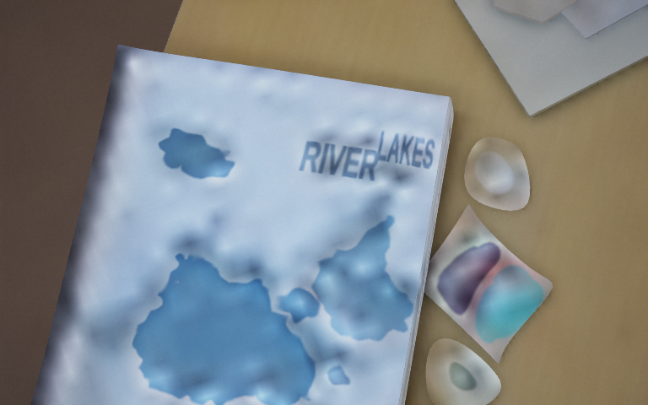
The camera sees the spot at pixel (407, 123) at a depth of 112.2 centimeters.
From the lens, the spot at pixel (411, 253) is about 109.2 centimeters away.
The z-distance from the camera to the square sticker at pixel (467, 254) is 112.2 centimeters.
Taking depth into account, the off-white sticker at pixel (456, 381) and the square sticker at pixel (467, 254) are 8.0 centimeters apart.
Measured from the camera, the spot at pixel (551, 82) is 115.9 centimeters away.
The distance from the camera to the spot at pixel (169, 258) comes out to 110.1 centimeters.
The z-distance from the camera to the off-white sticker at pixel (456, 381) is 109.2 centimeters.
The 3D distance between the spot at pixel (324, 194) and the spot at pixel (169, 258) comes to 10.0 centimeters.
